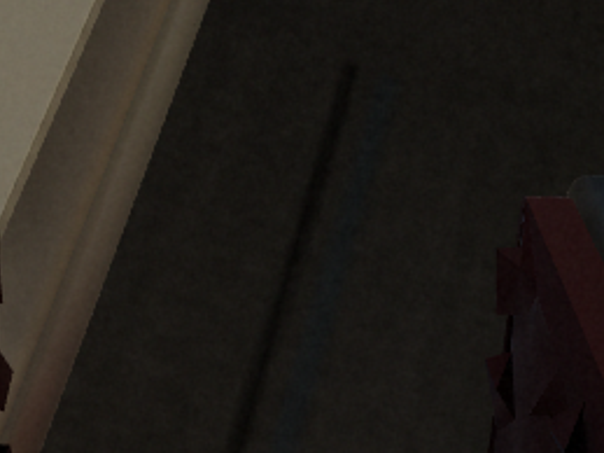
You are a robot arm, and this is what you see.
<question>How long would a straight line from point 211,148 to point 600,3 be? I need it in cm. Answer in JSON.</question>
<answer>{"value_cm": 37}</answer>
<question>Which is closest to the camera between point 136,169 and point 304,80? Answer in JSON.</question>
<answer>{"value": "point 136,169"}</answer>
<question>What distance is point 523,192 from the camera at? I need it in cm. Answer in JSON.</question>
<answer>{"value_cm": 126}</answer>
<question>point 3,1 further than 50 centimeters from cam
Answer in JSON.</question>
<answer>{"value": false}</answer>
